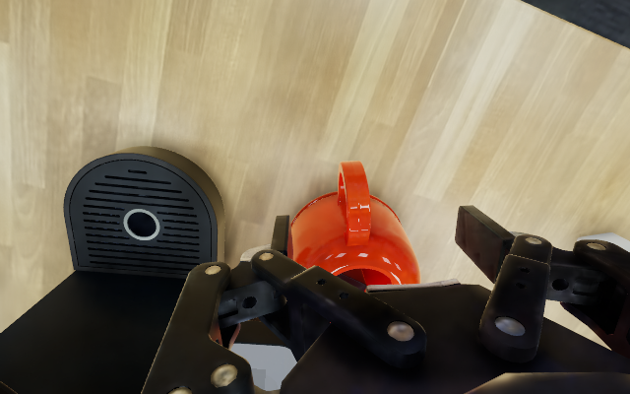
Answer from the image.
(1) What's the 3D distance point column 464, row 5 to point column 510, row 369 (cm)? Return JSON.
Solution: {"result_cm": 25}
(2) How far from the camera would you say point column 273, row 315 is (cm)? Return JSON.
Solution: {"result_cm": 12}
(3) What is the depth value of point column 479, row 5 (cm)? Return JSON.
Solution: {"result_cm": 23}
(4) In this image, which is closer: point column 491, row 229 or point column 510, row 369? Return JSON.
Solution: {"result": "point column 510, row 369"}
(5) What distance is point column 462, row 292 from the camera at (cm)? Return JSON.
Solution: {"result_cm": 10}
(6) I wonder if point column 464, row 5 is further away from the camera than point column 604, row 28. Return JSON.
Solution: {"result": false}
